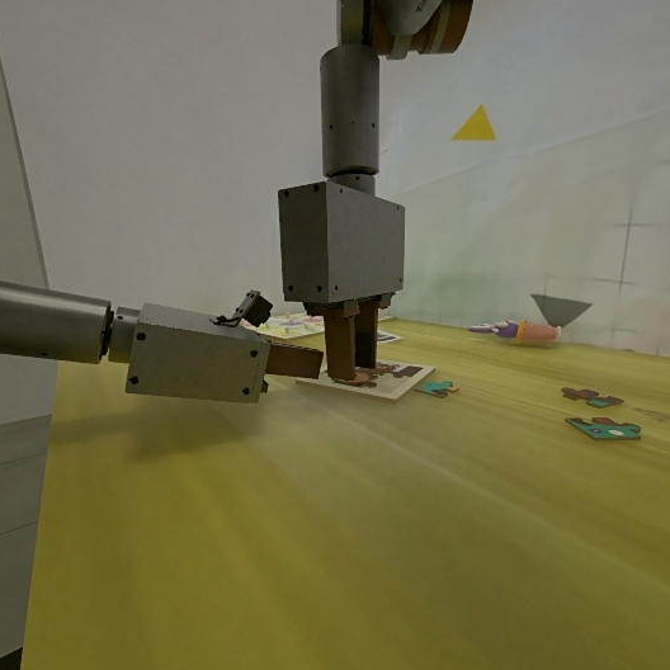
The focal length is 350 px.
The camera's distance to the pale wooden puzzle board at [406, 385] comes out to 327 millimeters.
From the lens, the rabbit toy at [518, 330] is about 489 millimeters away.
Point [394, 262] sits 348 millimeters from the camera.
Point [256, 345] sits 234 millimeters from the camera.
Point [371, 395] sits 305 millimeters from the camera.
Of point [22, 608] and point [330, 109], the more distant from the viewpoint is point [22, 608].
